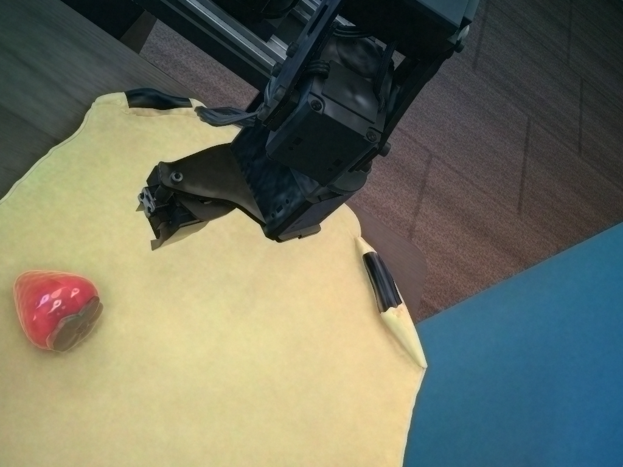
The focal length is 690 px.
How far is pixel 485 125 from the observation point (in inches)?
85.63

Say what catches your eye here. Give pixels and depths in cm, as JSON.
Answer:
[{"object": "red strawberry", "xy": [39, 294], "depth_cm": 34.4}]

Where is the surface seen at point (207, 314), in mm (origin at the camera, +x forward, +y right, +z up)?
(431, -66, -51)

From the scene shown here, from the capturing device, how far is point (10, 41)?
1.485ft

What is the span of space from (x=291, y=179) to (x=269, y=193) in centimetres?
1.7

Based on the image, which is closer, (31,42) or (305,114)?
(305,114)

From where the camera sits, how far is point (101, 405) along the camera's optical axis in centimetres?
36.9

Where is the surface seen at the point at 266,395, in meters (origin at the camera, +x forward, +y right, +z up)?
(0.426, -0.028, -0.101)

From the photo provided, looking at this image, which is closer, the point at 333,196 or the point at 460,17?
the point at 460,17

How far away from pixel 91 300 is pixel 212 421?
0.104m

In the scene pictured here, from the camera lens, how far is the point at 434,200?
1849 millimetres

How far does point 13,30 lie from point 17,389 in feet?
0.805

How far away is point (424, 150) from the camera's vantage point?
6.349ft

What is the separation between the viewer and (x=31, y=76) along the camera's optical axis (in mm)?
448

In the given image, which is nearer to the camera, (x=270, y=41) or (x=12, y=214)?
(x=12, y=214)

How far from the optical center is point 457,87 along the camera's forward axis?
219.3 centimetres

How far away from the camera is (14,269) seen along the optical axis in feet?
1.243

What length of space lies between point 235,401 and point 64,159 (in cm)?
18.3
